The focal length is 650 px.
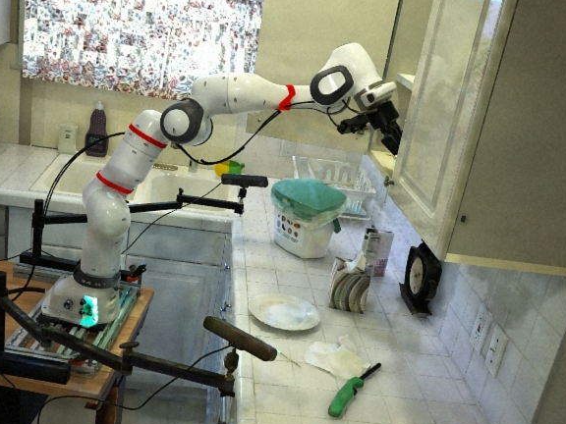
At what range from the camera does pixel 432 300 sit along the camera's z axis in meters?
2.068

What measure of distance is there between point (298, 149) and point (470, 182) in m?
2.010

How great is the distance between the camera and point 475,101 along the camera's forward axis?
118.7 centimetres

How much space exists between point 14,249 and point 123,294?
780 millimetres

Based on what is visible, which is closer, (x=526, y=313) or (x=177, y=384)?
(x=526, y=313)

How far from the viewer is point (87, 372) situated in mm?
1696

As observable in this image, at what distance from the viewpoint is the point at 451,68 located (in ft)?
4.307

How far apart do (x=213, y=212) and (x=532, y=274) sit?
1430 mm

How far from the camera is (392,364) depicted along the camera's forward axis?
5.860 ft

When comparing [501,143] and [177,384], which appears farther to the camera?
[177,384]

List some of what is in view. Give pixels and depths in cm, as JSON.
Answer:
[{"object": "striped tissue box", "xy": [345, 286], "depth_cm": 200.6}, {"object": "green handled gas lighter", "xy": [339, 399], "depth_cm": 155.1}, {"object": "pail", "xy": [313, 219], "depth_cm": 225.9}, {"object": "crumpled napkin", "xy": [319, 353], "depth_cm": 173.6}]

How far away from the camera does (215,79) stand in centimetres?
170.5

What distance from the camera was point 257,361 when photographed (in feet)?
5.522

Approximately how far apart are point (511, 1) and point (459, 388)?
1.035m

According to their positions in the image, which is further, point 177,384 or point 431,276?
point 177,384

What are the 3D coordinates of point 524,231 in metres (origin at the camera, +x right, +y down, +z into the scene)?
(0.469, 0.037, 1.276)

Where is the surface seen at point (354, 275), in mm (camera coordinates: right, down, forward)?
(217, 194, 1993)

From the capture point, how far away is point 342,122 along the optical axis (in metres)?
1.669
